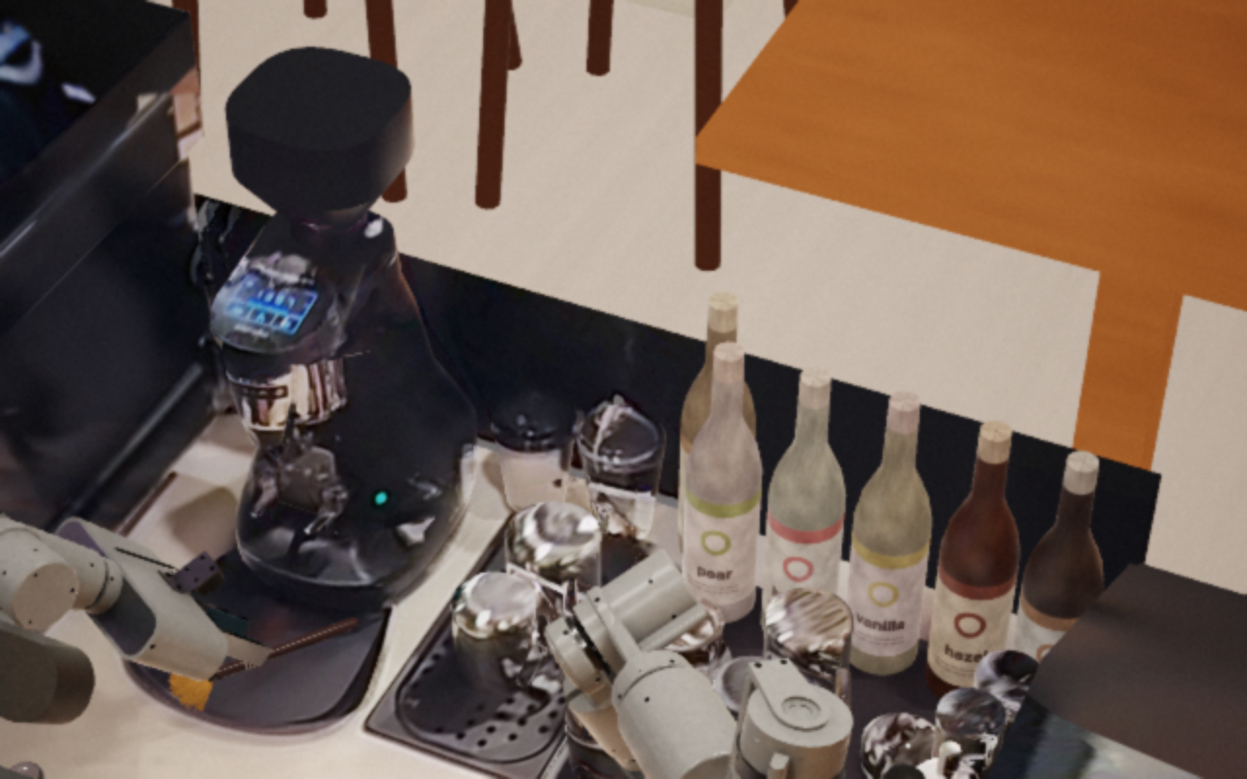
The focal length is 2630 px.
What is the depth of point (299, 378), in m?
2.322
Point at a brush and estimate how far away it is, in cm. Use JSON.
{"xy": [332, 630], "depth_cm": 238.6}
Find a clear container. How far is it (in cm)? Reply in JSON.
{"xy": [624, 443], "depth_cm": 242.2}
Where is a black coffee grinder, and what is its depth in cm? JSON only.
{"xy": [295, 308], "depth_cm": 221.7}
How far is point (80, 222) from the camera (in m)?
2.207
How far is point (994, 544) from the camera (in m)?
2.212
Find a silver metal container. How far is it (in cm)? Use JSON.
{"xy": [503, 626], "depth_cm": 229.1}
